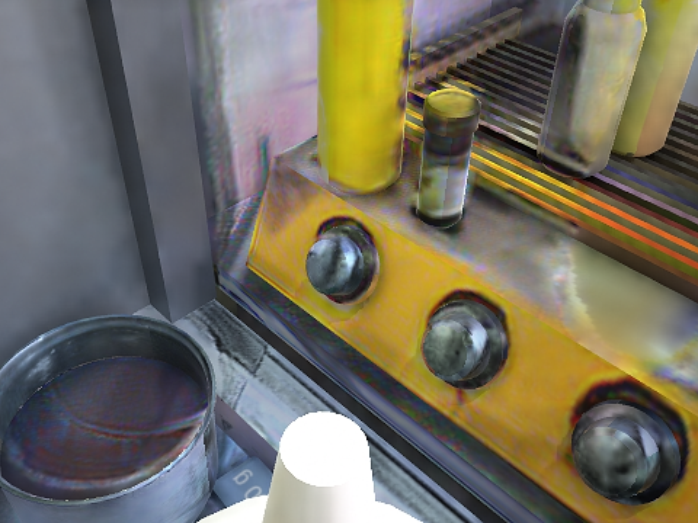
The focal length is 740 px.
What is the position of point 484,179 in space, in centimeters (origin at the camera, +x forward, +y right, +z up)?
(55.5, 10.1, 6.1)

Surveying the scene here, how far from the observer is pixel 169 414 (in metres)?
0.570

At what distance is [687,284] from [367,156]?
0.734ft

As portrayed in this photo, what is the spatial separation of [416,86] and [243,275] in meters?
0.230

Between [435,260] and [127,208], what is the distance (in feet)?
0.866

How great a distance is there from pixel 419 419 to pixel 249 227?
0.271 meters

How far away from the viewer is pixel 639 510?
437mm

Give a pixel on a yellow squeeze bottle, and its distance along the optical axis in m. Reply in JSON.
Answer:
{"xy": [374, 96], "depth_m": 0.498}

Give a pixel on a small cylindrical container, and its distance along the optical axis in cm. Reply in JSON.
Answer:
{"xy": [457, 130], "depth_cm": 46.7}

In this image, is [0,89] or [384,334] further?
[384,334]

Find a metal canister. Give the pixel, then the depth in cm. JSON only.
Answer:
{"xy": [131, 439], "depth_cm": 55.1}

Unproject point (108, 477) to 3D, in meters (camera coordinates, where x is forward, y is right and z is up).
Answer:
(0.526, -0.173, -0.155)

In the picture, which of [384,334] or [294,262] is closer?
[384,334]

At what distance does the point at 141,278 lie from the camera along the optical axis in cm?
65.3

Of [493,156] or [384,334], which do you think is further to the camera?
[493,156]

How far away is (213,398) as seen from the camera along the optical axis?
0.528m

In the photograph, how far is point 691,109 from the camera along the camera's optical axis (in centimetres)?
64.0

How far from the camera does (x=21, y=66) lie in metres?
0.481

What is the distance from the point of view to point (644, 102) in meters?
0.545

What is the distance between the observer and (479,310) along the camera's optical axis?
18.85 inches
